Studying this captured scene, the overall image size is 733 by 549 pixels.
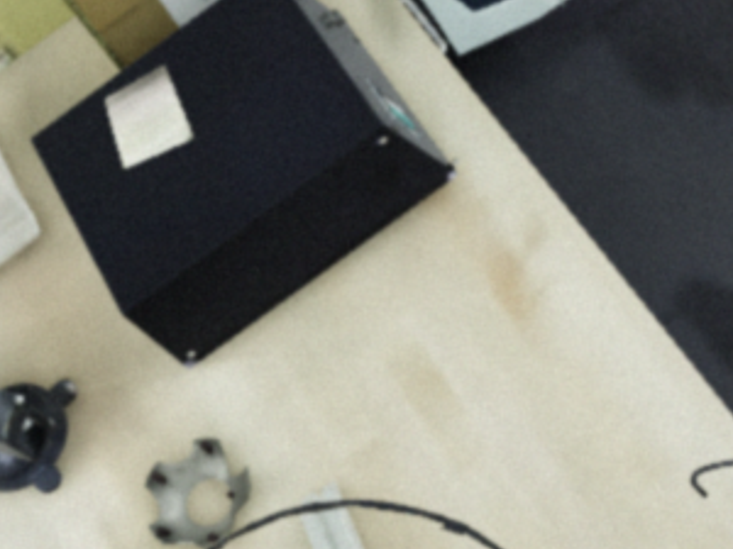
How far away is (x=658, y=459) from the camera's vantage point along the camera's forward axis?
4.248 feet

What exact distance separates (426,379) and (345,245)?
0.555 feet

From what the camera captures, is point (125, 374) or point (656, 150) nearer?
point (125, 374)

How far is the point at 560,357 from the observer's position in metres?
1.368

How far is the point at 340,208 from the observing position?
4.677 ft

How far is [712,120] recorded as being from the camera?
2.414 meters

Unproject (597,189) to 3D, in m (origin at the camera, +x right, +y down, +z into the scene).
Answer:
(0.388, -0.143, 2.430)

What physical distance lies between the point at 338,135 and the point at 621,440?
0.391m

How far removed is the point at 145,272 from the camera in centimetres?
138.4

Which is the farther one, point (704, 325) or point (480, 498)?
point (704, 325)

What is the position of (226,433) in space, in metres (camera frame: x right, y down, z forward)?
(-0.142, 0.161, 1.453)

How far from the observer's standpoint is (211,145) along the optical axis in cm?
142.3

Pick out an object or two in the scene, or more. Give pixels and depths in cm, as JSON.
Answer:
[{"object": "dark grey bench vise", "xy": [28, 416], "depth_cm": 145.4}, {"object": "black box", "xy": [309, 142], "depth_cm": 138.5}]

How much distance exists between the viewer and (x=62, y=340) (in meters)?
1.569

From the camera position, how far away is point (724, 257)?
7.557 feet

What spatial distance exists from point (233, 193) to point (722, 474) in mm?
524

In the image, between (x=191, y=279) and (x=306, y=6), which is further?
(x=306, y=6)

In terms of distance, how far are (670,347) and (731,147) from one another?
44.34 inches
